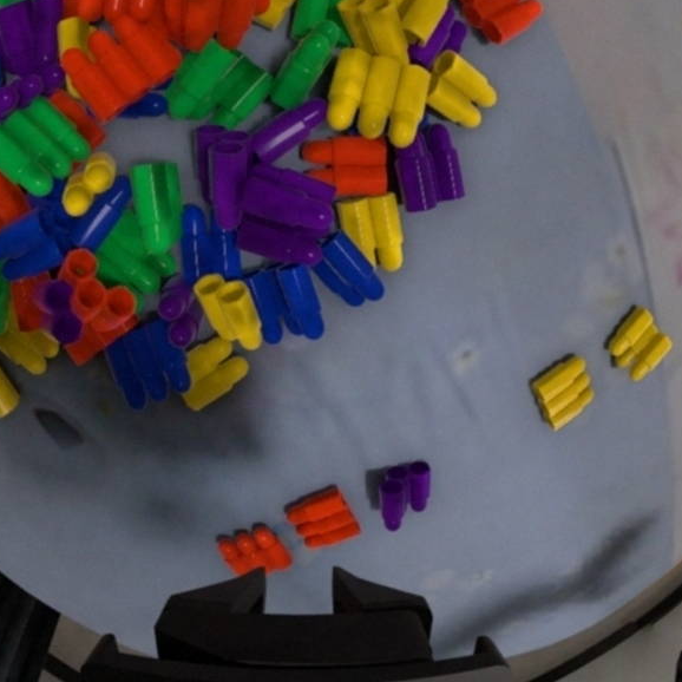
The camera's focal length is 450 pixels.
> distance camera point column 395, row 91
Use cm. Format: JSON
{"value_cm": 17.5}
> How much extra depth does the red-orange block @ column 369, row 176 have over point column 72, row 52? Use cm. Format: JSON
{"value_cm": 6.3}
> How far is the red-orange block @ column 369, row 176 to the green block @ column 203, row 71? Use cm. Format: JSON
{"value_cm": 8.9}
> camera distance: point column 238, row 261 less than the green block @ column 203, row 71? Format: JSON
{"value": false}
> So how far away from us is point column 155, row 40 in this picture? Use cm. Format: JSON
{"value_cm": 15.1}
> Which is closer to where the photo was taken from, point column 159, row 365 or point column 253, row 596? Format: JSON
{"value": "point column 253, row 596"}
